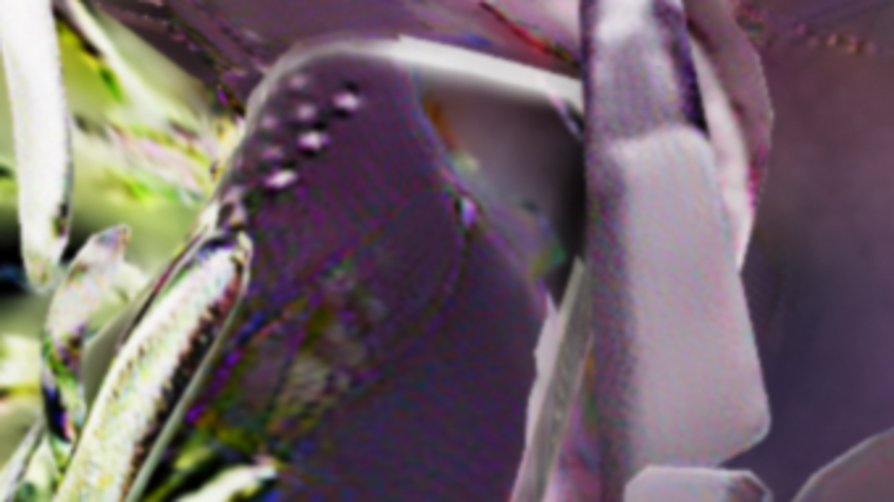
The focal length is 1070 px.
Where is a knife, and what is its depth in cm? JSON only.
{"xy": [653, 442], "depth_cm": 15.2}
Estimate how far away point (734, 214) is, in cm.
16.9
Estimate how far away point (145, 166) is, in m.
0.238
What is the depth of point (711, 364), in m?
0.155
